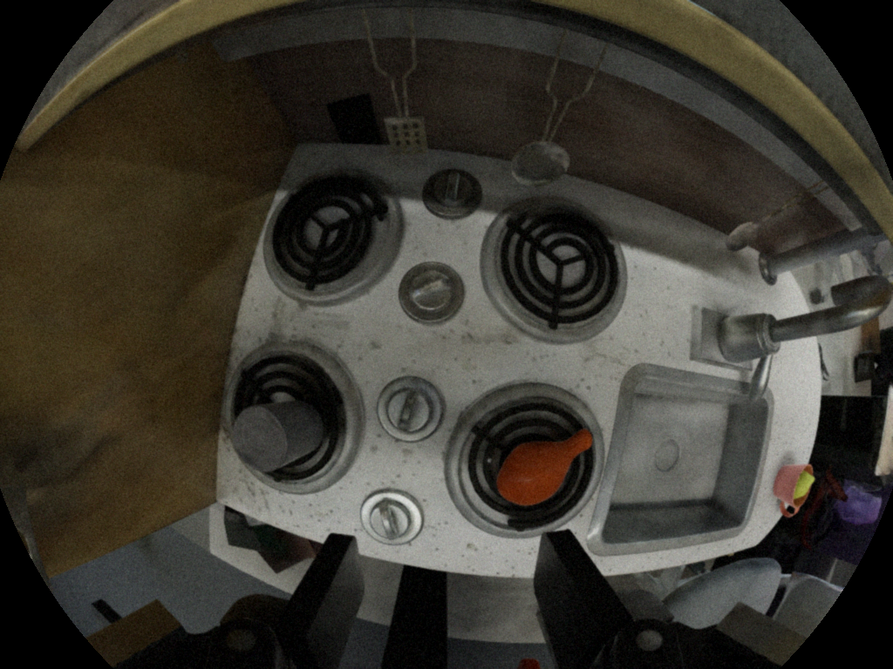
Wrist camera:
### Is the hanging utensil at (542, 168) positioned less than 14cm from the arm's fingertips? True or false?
false

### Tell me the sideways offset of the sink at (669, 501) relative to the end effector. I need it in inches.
10.8in right, approximately.

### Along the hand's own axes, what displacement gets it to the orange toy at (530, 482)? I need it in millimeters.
Shift 56mm right, 40mm down and 125mm forward.

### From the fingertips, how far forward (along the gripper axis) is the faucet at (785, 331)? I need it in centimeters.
9.0cm or so.

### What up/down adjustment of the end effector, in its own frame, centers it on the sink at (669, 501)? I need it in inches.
Shift 5.8in down.

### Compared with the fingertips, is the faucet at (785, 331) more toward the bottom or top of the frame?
The faucet at (785, 331) is nearer the top of the frame than the fingertips.

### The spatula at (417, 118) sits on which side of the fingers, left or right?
Should be left.

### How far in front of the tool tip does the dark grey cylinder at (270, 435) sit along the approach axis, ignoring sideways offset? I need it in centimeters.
It's 9.8cm.

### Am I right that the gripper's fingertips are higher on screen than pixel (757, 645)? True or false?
True.

